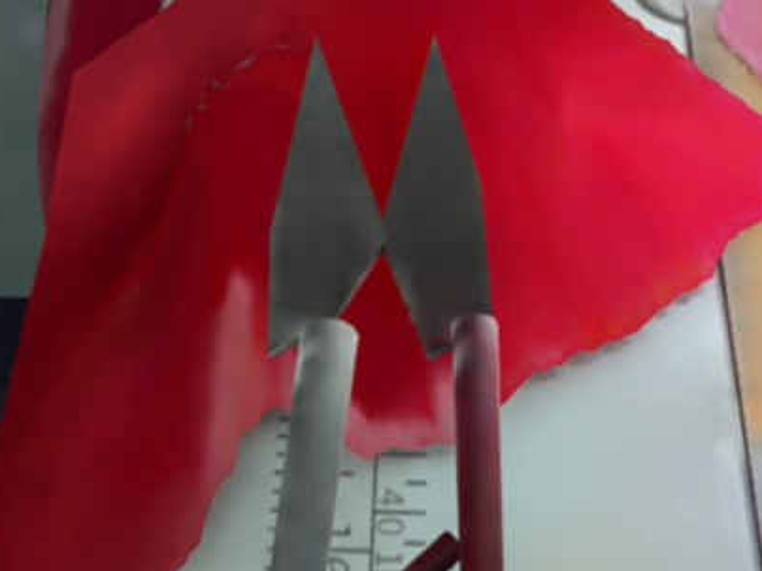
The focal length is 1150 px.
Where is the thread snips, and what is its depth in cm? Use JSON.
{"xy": [446, 204], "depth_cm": 13.2}
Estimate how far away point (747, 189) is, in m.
0.23
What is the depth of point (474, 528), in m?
0.11
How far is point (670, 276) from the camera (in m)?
0.22
